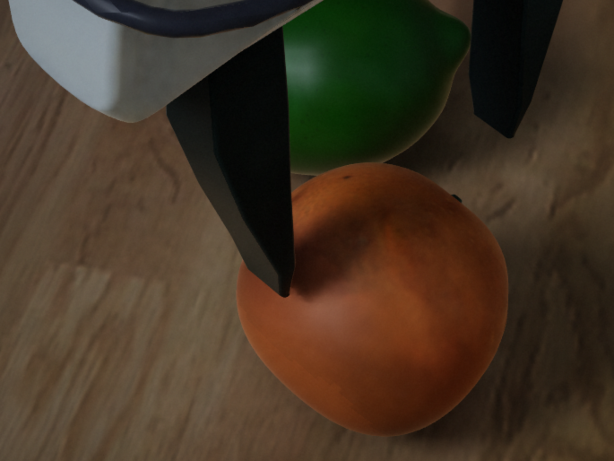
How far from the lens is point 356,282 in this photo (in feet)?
1.99

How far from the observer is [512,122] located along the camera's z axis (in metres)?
0.63

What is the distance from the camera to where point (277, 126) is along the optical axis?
548 mm

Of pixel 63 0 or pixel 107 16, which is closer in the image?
pixel 107 16

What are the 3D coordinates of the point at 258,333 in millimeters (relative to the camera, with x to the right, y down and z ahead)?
(-14, 29, 623)

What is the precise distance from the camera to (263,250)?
0.58 m

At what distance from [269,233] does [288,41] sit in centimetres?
13.1

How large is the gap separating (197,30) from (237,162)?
0.393 ft

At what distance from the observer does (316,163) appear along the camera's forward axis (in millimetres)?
708

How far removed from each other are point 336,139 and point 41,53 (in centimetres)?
21.0

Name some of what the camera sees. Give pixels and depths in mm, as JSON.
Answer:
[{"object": "orange fruit", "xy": [364, 296], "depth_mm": 604}]

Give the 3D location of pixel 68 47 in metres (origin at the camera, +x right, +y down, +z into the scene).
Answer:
(-0.052, -0.040, 0.485)

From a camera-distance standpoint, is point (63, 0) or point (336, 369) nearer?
point (63, 0)

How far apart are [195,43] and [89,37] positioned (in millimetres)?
28

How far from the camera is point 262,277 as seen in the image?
1.975ft

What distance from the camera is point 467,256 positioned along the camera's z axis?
614 millimetres

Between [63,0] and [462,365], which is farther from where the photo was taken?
[462,365]

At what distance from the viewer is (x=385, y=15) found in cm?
69.1
